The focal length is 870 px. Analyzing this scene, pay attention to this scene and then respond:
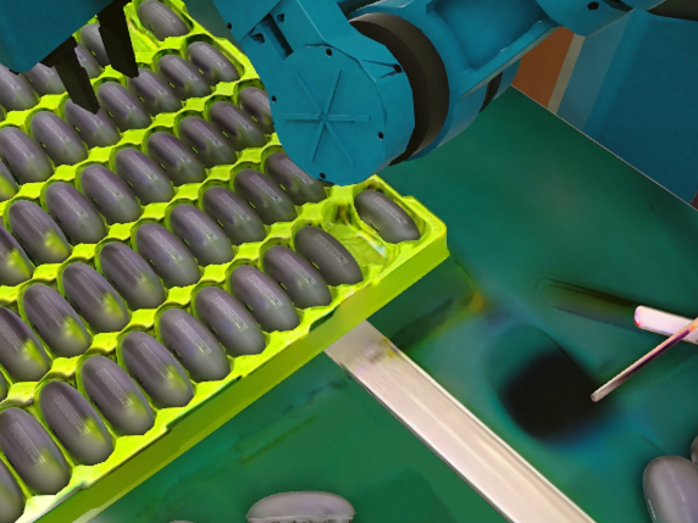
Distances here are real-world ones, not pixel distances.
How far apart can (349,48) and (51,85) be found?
16.00 inches

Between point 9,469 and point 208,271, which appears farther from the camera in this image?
point 208,271

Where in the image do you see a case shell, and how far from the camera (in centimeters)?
(109, 185), 65.9 centimeters

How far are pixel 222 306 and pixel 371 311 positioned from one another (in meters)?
0.113

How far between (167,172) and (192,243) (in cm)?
8.0

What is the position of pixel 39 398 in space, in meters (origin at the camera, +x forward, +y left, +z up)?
(0.556, 0.199, -0.088)

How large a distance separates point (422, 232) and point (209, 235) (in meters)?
0.165

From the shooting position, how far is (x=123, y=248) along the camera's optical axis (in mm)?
626

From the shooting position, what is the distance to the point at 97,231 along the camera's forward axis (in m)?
0.641

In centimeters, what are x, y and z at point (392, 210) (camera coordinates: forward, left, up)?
(67.1, -3.3, 4.0)

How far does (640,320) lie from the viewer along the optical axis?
668 millimetres

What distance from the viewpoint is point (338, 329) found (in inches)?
24.85

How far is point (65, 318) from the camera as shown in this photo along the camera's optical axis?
58.3cm

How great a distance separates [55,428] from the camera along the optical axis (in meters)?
0.543

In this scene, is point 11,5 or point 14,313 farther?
point 14,313

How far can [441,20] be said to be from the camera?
442mm

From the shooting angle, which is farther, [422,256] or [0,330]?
[422,256]

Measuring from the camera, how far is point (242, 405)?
0.591 metres
